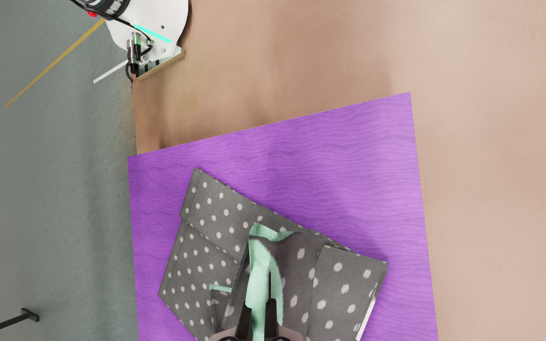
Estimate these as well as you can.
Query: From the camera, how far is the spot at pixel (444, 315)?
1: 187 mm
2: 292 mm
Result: 2
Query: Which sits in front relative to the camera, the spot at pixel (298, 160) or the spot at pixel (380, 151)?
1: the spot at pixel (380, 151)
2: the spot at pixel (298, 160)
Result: 1
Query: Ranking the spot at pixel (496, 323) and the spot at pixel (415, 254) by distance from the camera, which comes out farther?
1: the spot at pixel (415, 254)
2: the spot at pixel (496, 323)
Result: 2
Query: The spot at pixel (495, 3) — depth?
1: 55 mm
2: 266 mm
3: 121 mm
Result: 2
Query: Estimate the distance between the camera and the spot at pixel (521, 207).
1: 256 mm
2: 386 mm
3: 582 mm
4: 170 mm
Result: 1
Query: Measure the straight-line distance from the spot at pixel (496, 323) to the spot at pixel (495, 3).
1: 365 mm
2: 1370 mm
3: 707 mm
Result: 1
